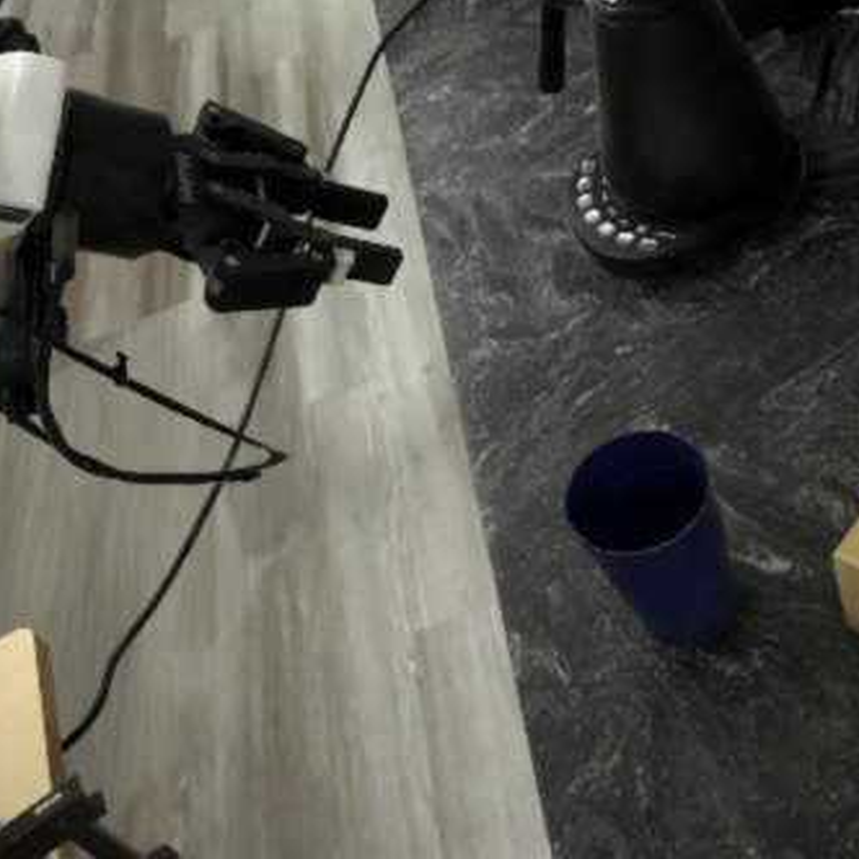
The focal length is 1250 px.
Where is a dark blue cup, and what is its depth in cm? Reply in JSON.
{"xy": [674, 570], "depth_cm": 65.7}
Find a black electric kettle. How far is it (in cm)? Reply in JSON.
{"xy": [715, 143], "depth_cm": 87.9}
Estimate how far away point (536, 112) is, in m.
1.126
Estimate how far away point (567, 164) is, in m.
1.063
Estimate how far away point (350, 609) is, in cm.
192.9
